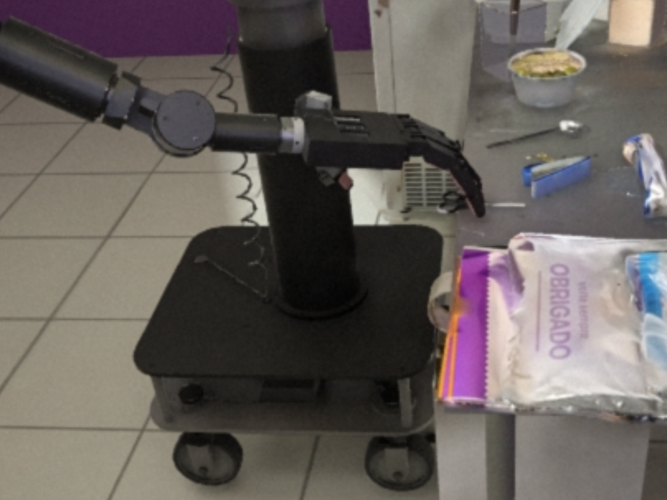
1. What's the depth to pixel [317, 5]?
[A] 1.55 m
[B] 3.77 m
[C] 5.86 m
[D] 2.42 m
[A]
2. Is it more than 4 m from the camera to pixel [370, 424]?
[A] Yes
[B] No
[B]
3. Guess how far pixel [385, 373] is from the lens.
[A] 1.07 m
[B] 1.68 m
[B]
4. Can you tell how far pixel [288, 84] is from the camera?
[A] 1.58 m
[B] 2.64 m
[A]
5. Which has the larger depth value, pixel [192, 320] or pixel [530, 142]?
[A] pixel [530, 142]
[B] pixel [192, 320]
[B]
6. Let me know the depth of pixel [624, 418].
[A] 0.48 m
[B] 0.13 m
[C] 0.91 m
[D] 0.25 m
[C]
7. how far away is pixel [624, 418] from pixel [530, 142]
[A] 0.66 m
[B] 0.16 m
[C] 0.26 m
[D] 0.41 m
[A]
